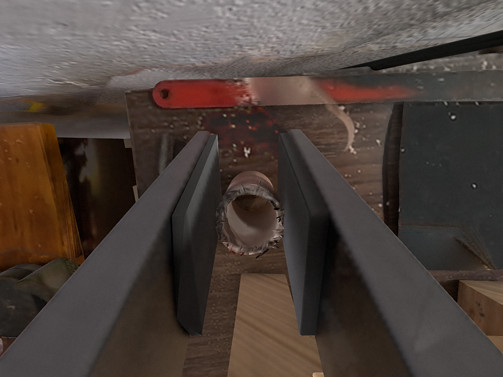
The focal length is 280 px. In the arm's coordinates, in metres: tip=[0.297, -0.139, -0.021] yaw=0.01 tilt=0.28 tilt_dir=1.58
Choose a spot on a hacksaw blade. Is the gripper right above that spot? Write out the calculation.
Hacksaw blade: at (453, 83)
Spot straight below the gripper: (250, 164)
Offset right in the picture ≈ 0.089 m
Offset up in the picture ≈ 0.034 m
Picture right, in the arm's axes = (cos(yaw), sin(yaw)) = (cos(0.01), sin(0.01)) = (1.000, 0.010)
Picture up, in the arm's axes = (-sin(yaw), cos(yaw)) = (-0.010, 1.000)
Move = offset right × picture right + offset up × picture up = 0.089 × (1.000, 0.010) + 0.034 × (-0.010, 1.000) = (0.089, 0.035) m
Goal = tip + move = (0.297, -0.139) + (0.089, 0.035) = (0.386, -0.104) m
Distance to move = √(0.089² + 0.035²) = 0.096 m
Lined up (within 0.02 m)? 0.096 ≥ 0.02, so no
